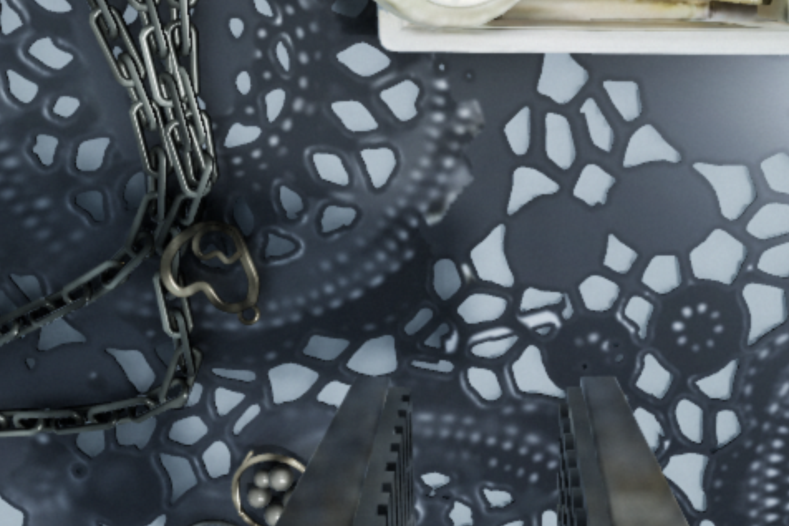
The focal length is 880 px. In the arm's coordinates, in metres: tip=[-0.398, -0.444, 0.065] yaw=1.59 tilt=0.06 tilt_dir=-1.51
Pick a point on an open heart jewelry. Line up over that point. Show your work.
Open heart jewelry: at (246, 261)
Spot straight below the gripper: (509, 297)
Offset right in the image ≈ -0.054 m
Offset up in the image ≈ 0.008 m
Image right, in the arm's axes = (cos(yaw), sin(yaw)) = (cos(1.59), sin(1.59)) = (-0.019, 1.000)
Image up, in the arm's axes = (-sin(yaw), cos(yaw)) = (-1.000, -0.019)
Move = offset right × image right + offset up × image up = -0.054 × (-0.019, 1.000) + 0.008 × (-1.000, -0.019) = (-0.007, -0.054) m
New position = tip + move = (-0.398, -0.444) + (-0.007, -0.054) = (-0.405, -0.498) m
Length of the move = √((-0.007)² + (-0.054)²) = 0.054 m
Lined up to begin with (within 0.02 m)? 0.054 ≥ 0.02, so no
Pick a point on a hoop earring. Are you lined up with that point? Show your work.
Hoop earring: at (269, 478)
Spot straight below the gripper: (509, 297)
Offset right in the image ≈ -0.052 m
Offset up in the image ≈ -0.041 m
Image right, in the arm's axes = (cos(yaw), sin(yaw)) = (cos(1.59), sin(1.59)) = (-0.019, 1.000)
Image up, in the arm's axes = (-sin(yaw), cos(yaw)) = (-1.000, -0.019)
Move = offset right × image right + offset up × image up = -0.052 × (-0.019, 1.000) + (-0.041) × (-1.000, -0.019) = (0.042, -0.051) m
New position = tip + move = (-0.398, -0.444) + (0.042, -0.051) = (-0.356, -0.495) m
Length of the move = √(0.042² + (-0.051)²) = 0.066 m
Lined up (within 0.02 m)? 0.066 ≥ 0.02, so no
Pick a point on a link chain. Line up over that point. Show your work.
Link chain: at (194, 120)
Spot straight below the gripper: (509, 297)
Offset right in the image ≈ -0.061 m
Offset up in the image ≈ 0.037 m
Image right, in the arm's axes = (cos(yaw), sin(yaw)) = (cos(1.59), sin(1.59)) = (-0.019, 1.000)
Image up, in the arm's axes = (-sin(yaw), cos(yaw)) = (-1.000, -0.019)
Move = offset right × image right + offset up × image up = -0.061 × (-0.019, 1.000) + 0.037 × (-1.000, -0.019) = (-0.036, -0.062) m
New position = tip + move = (-0.398, -0.444) + (-0.036, -0.062) = (-0.434, -0.506) m
Length of the move = √((-0.036)² + (-0.062)²) = 0.072 m
Lined up to begin with (within 0.02 m)? 0.072 ≥ 0.02, so no
